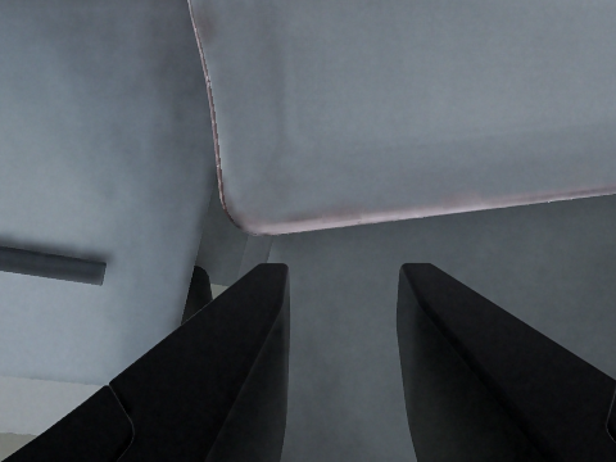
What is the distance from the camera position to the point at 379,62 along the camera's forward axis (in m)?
0.166

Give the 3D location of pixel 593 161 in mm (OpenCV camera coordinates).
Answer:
(92, -23, 187)

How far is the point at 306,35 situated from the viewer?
159 millimetres

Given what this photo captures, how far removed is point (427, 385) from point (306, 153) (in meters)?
0.115

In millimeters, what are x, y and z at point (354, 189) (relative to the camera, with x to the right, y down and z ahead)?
(14, -12, 171)

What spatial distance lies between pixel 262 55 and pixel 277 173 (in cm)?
3.3

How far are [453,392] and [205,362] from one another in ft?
0.076

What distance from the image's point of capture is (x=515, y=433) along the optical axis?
4.2 centimetres

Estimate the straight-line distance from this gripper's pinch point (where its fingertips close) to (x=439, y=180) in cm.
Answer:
10.4

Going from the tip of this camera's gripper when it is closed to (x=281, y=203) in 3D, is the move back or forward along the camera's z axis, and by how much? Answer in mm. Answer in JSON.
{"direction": "forward", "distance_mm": 85}

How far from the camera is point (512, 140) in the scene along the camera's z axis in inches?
7.20

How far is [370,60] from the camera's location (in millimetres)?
165

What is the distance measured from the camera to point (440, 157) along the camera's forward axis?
0.584 ft

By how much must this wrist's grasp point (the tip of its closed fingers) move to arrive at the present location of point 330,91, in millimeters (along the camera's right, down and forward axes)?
(1, -49, 84)

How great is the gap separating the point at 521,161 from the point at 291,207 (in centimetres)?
7.5

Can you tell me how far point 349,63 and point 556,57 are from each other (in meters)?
0.066

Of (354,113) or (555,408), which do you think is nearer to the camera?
(555,408)

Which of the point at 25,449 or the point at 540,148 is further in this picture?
the point at 540,148

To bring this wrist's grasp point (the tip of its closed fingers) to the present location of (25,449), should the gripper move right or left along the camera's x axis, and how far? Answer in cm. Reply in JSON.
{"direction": "left", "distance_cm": 2.4}

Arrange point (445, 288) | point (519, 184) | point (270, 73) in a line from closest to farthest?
point (445, 288) → point (270, 73) → point (519, 184)

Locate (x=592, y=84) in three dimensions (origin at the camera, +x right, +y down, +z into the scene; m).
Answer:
(0.090, -0.047, 0.183)

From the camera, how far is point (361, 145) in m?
0.173

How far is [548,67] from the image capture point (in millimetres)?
178

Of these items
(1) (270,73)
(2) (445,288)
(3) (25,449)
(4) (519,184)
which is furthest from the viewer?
(4) (519,184)

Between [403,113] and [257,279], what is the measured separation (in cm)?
11.5

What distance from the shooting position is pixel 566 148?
0.611 ft
